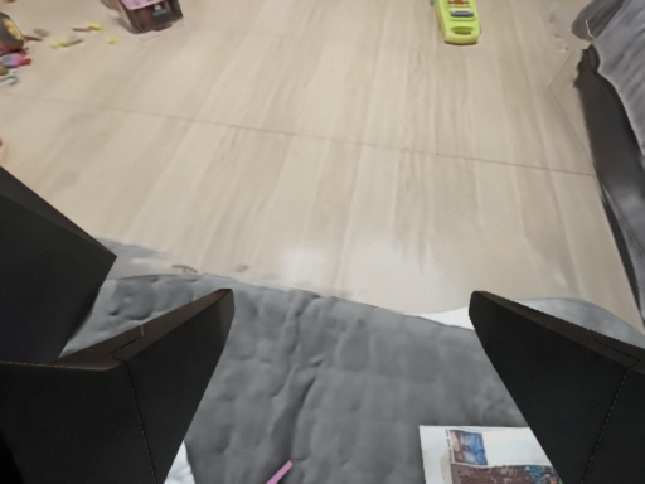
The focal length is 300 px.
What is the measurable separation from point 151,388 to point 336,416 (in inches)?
12.51

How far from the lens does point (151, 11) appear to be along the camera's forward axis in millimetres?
1222

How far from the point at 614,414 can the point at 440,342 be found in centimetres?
35.0

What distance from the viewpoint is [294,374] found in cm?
35.3

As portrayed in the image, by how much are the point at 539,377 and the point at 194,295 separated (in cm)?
39.0

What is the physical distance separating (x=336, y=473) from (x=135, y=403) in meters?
0.33

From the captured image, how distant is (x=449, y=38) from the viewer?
4.122 ft

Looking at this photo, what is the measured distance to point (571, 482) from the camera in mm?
69

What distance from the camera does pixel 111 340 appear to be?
0.218ft

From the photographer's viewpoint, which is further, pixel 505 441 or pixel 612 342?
pixel 505 441

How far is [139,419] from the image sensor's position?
62mm

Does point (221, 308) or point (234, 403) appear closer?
point (221, 308)

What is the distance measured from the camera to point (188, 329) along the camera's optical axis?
7.8cm

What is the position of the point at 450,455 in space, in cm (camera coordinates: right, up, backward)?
(13.3, -22.3, -31.0)

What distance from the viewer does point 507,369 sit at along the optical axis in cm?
8.8

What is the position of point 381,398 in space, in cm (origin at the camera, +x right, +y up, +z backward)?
(6.8, -18.1, -34.4)

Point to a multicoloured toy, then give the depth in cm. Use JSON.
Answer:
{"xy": [14, 66], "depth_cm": 116.6}

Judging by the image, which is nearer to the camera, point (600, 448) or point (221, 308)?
point (600, 448)
